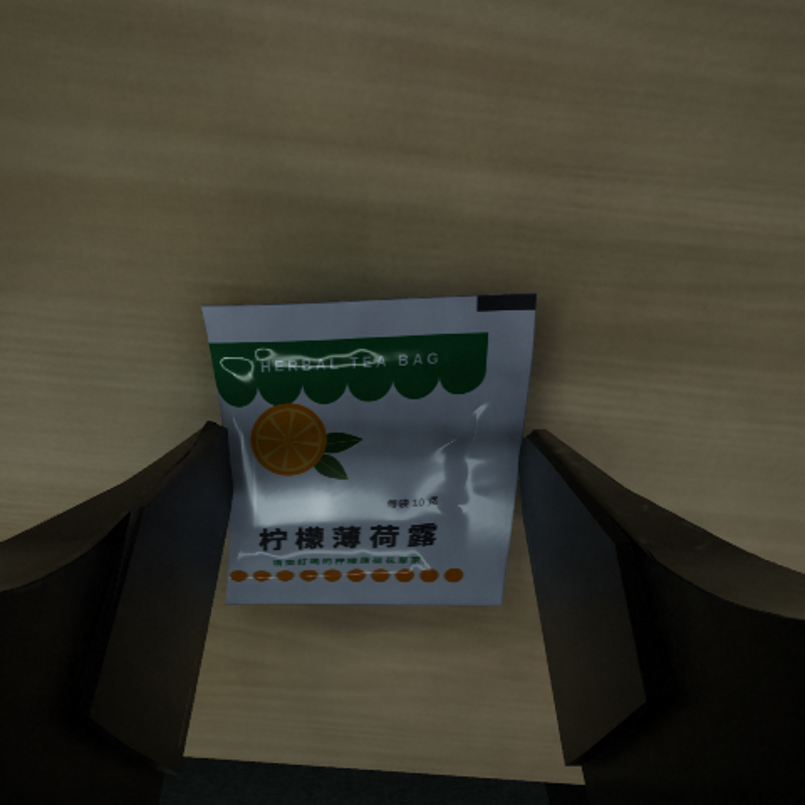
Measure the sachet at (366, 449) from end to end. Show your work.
Real size ≈ 6.4 cm
Edge pixels: (229, 449), (519, 449)
Size in pixels = 519 − 229 = 290 px
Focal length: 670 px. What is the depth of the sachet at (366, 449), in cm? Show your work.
Distance from the camera = focal length × real size ÷ size in pixels = 670 × 6.4 ÷ 290 = 14.8 cm
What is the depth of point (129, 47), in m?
0.14
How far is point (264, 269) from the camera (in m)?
0.15
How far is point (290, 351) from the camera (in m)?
0.14
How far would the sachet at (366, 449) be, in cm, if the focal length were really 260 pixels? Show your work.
Distance from the camera = focal length × real size ÷ size in pixels = 260 × 6.4 ÷ 290 = 5.7 cm
